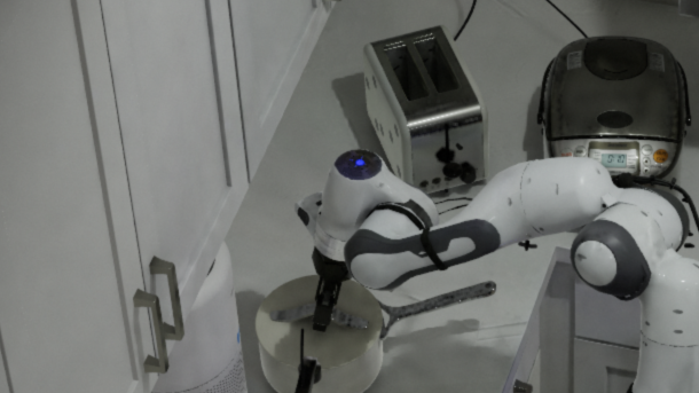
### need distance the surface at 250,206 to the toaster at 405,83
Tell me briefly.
The distance of the surface at 250,206 from the toaster at 405,83 is about 0.35 metres.

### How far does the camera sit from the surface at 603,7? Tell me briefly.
Seen from the camera, the surface at 603,7 lies at a depth of 5.10 metres.

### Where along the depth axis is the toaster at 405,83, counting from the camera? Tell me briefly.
The depth of the toaster at 405,83 is 4.85 metres.

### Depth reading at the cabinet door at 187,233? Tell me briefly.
The cabinet door at 187,233 lies at roughly 3.85 metres from the camera.

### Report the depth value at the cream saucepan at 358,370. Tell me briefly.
From the viewpoint of this photo, the cream saucepan at 358,370 is 4.40 metres away.

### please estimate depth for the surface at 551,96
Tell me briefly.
The distance between the lens and the surface at 551,96 is 4.67 metres.

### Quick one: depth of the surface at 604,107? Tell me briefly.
From where the picture was taken, the surface at 604,107 is about 4.61 metres away.

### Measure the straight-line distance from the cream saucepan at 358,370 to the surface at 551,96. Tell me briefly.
Straight-line distance, the cream saucepan at 358,370 to the surface at 551,96: 0.61 metres.

